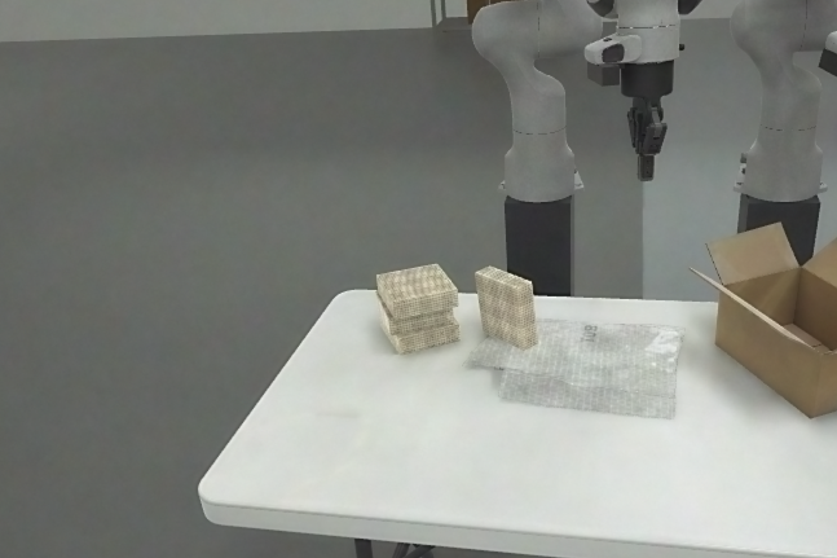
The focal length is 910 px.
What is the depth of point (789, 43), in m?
1.691
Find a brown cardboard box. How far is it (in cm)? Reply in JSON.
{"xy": [800, 346], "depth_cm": 116.8}
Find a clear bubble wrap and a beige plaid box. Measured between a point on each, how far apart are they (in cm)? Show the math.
Clear bubble wrap: at (633, 360), depth ~ 132.0 cm
Beige plaid box: at (427, 291), depth ~ 136.7 cm
Offset in the image plane ~ 31.9 cm
Depth offset = 136.7 - 132.0 = 4.7 cm
Straight-line distance = sqrt(offset in the image plane**2 + depth offset**2) = sqrt(31.9**2 + 4.7**2) = 32.2 cm
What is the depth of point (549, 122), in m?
1.840
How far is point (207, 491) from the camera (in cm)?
113.6
